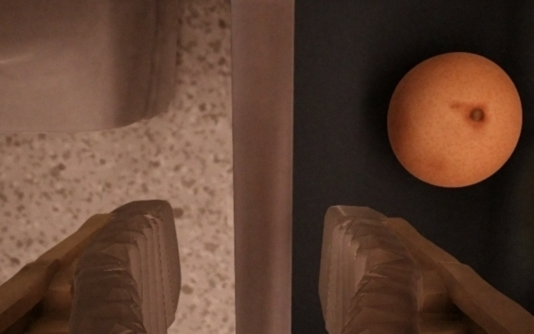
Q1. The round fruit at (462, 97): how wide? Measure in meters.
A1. 0.054 meters

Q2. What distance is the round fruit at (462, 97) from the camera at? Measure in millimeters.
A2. 229 millimeters

